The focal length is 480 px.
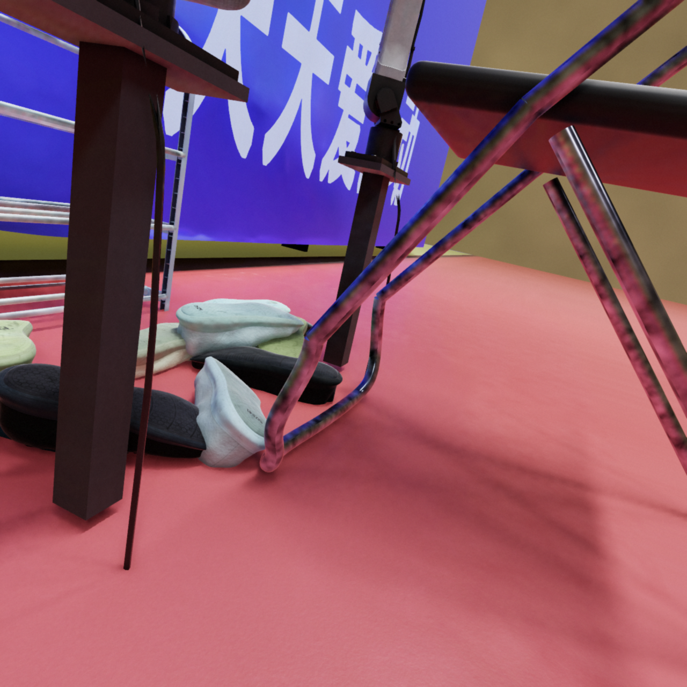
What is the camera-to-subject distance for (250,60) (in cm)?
166.1

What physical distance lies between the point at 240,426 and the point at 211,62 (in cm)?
37.0

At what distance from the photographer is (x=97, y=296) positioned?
38.0 cm

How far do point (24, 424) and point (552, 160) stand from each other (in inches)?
26.89

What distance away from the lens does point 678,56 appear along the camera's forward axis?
2.099 ft

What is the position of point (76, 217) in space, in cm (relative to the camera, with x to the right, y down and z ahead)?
(-20.9, -9.8, 37.4)

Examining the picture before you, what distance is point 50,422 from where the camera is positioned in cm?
50.8

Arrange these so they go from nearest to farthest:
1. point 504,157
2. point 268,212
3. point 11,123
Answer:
point 504,157
point 11,123
point 268,212

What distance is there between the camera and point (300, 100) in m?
2.030

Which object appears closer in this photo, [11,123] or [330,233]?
[11,123]

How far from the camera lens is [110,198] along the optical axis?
1.176 feet

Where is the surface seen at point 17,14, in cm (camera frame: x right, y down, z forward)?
(-21.0, -21.2, 30.8)

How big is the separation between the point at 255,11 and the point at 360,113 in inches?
43.27

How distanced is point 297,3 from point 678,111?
6.112 feet

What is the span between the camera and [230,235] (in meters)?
1.852

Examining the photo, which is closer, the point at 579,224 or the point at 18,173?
the point at 579,224

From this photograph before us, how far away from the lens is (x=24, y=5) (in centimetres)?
28.2
